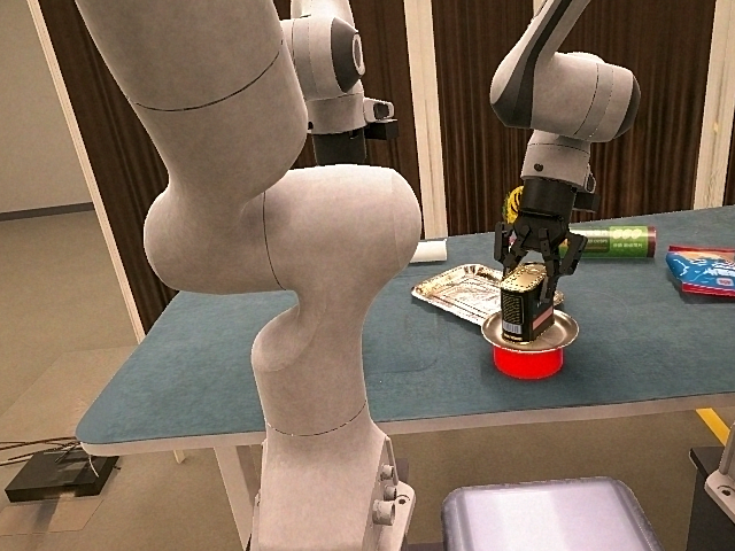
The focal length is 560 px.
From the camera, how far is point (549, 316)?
85.0cm

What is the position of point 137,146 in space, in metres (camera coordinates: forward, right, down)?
(1.544, -0.632, -0.355)

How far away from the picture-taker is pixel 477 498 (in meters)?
0.600

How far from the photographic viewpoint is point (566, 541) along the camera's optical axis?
53.9cm

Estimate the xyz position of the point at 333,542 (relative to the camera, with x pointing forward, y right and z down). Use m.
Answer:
(0.521, -0.031, 0.247)

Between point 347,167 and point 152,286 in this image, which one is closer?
point 347,167

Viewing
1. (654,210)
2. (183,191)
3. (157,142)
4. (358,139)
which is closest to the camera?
(157,142)

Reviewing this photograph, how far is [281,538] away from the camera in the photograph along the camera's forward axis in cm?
52.9

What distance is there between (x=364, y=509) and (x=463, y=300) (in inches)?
23.69

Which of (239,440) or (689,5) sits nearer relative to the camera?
(239,440)

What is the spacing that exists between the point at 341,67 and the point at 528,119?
0.797ft

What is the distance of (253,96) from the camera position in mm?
344

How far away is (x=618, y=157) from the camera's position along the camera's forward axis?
5.437 ft

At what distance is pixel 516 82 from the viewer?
682 mm

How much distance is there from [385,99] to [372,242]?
44.62 inches

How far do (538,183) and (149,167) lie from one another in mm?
1164

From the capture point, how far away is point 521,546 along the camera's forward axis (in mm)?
540
